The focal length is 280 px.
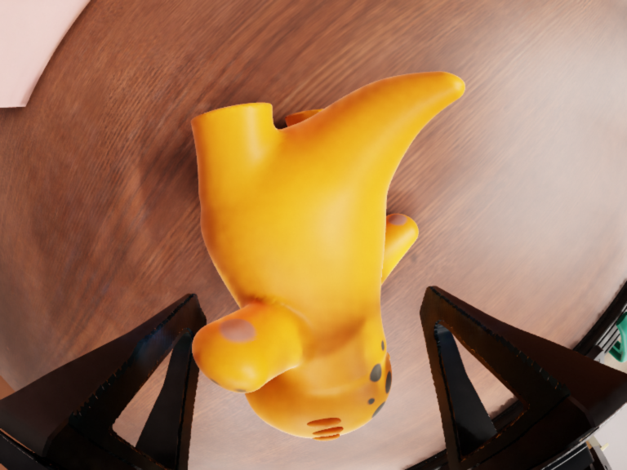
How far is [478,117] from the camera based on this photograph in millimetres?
108

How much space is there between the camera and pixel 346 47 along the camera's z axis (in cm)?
9.9

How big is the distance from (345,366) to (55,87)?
205 millimetres

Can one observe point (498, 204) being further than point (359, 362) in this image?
Yes

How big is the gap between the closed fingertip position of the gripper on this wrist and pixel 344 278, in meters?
0.032

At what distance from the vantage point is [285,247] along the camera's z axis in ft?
0.211

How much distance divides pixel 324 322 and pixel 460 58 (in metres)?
0.128

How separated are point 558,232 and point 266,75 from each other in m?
0.189

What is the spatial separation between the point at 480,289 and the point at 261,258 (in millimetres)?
133

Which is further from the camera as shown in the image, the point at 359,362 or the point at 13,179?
the point at 13,179

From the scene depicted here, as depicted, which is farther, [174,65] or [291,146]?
[174,65]

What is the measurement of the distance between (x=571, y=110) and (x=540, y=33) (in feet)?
0.161

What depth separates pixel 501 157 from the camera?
0.114 m

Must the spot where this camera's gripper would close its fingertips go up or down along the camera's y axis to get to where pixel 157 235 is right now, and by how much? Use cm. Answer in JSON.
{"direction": "up", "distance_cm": 2.6}

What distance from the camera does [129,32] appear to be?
0.296 feet

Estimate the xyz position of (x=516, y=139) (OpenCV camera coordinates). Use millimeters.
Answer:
(105, -50, 111)

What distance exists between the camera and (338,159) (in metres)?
0.061

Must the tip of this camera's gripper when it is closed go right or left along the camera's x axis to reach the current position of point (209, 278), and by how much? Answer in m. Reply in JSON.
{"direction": "left", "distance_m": 0.053}

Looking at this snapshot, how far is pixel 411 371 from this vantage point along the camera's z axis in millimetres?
157

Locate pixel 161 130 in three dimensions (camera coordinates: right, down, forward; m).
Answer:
(-0.070, -0.048, 0.108)

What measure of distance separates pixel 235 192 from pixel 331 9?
0.097 m

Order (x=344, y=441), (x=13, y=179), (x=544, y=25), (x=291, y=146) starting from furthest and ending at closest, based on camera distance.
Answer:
(x=344, y=441)
(x=13, y=179)
(x=544, y=25)
(x=291, y=146)

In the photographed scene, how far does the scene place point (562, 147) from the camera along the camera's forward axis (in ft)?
0.364

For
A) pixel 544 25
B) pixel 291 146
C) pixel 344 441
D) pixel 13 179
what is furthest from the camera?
pixel 344 441

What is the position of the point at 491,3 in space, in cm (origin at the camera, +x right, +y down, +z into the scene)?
(9.3, -12.0, 8.7)

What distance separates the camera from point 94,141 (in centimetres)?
10.8

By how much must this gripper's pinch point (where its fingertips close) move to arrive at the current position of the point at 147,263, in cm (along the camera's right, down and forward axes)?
(-8.9, -1.1, 3.1)
